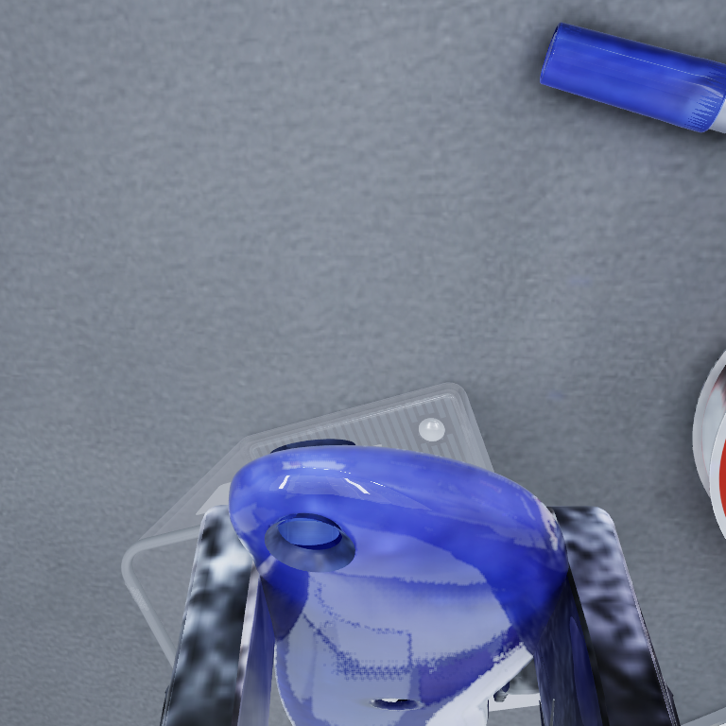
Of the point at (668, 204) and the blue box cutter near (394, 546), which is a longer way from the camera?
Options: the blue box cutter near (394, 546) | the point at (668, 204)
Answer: the point at (668, 204)
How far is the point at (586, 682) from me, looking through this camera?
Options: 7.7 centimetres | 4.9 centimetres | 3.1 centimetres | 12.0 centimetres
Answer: 7.7 centimetres
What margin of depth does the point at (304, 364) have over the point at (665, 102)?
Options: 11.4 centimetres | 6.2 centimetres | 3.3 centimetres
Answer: 6.2 centimetres
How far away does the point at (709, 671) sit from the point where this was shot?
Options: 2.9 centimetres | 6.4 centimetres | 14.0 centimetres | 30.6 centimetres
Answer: 30.6 centimetres
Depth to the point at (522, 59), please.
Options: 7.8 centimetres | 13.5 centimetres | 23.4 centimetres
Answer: 23.4 centimetres
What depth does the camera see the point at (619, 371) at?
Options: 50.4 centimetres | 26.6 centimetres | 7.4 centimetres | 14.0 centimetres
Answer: 26.6 centimetres
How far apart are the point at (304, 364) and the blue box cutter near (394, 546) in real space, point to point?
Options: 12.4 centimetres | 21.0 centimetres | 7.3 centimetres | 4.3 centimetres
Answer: 21.0 centimetres
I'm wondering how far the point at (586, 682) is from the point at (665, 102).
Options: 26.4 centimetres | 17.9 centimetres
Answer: 17.9 centimetres
